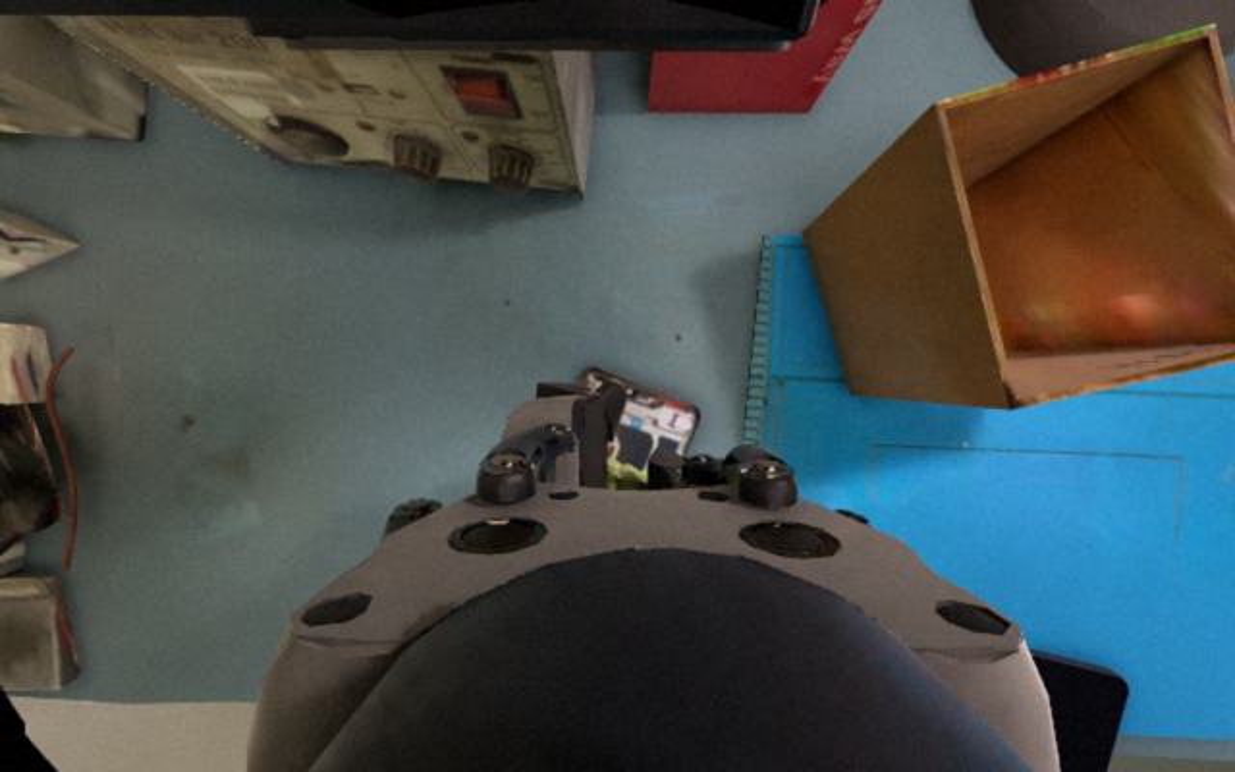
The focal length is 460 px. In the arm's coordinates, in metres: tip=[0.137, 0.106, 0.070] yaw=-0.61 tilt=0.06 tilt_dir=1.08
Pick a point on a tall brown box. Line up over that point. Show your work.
Tall brown box: at (1000, 307)
Spot straight below the gripper: (627, 430)
Offset right in the image ≈ 0.223 m
Offset up in the image ≈ 0.074 m
Image right, in the arm's axes = (cos(yaw), sin(yaw)) = (cos(-0.61), sin(-0.61)) = (0.820, -0.573)
Image up, in the arm's axes = (-sin(yaw), cos(yaw)) = (0.573, 0.820)
Move = offset right × image right + offset up × image up = 0.223 × (0.820, -0.573) + 0.074 × (0.573, 0.820) = (0.225, -0.067) m
Target = tip + move = (0.137, 0.106) + (0.225, -0.067) = (0.362, 0.039) m
Length of the move = √(0.225² + (-0.067)²) = 0.235 m
Lined up to begin with (within 0.02 m)? 0.235 ≥ 0.02, so no
